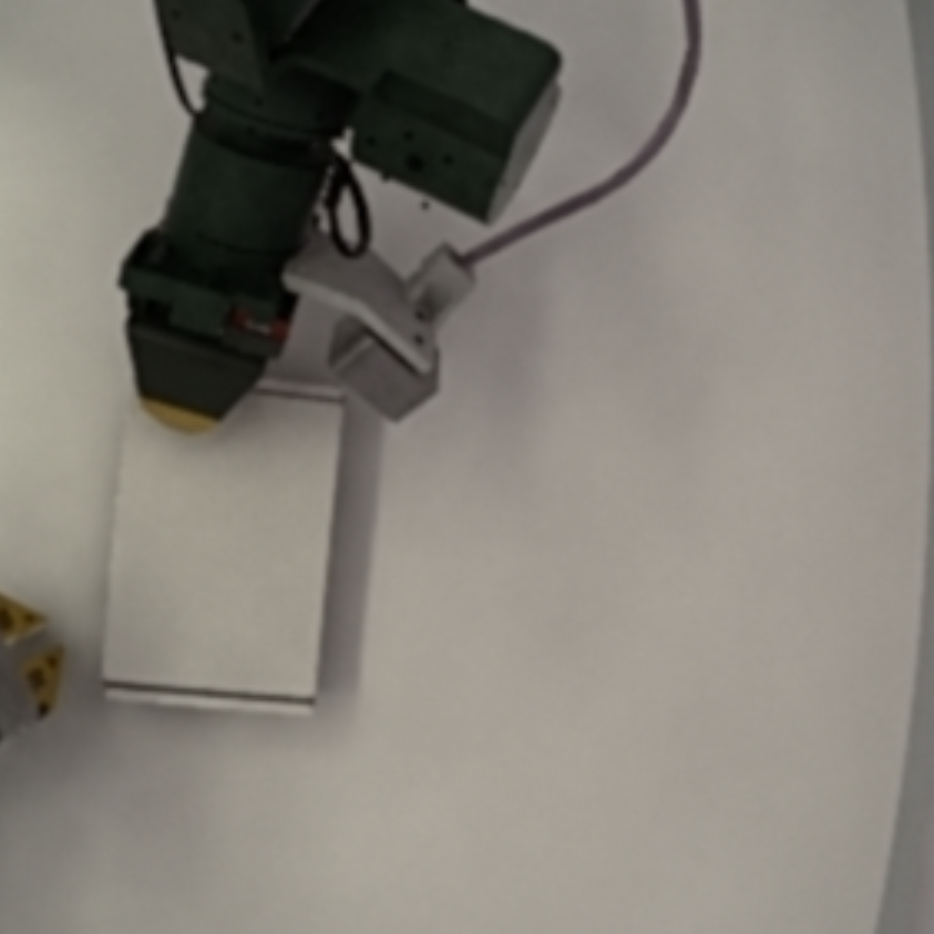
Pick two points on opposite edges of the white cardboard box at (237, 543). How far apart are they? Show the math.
True size: about 10.0 cm
Opposite edges: (113, 531), (328, 552)
Apparent size = sqrt((328 - 113)^2 + (552 - 531)^2) = 216 px
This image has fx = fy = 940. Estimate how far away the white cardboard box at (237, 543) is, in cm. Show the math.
Distance = focal length * true size / apparent size = 940 * 10.0 / 216 = 43.5 cm
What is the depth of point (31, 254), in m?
0.435
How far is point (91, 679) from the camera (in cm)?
44.6
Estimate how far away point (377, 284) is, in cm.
36.2
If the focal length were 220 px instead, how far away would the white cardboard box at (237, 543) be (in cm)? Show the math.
Distance = focal length * true size / apparent size = 220 * 10.0 / 216 = 10.2 cm
